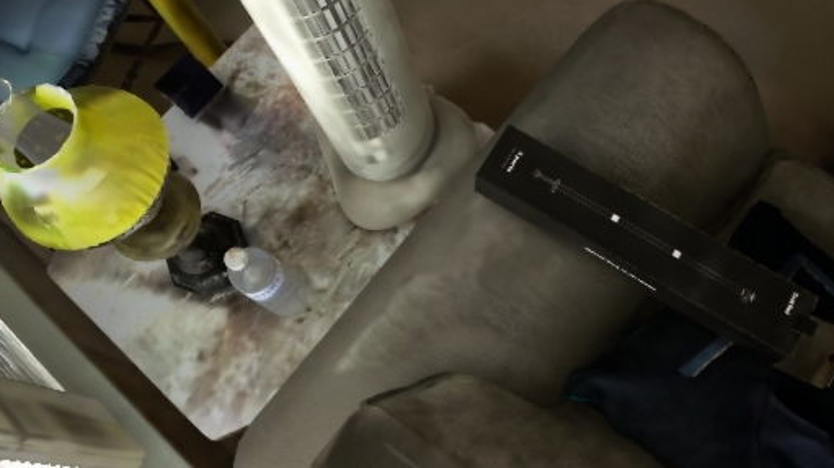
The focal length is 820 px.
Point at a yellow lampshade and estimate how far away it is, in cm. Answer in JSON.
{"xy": [108, 155], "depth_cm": 92.5}
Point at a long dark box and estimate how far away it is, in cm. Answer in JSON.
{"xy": [717, 269], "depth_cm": 100.4}
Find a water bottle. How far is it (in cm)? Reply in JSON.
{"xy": [275, 289], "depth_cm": 114.2}
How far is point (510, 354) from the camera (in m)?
1.052
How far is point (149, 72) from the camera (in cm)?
217.7
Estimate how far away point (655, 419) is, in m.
1.048
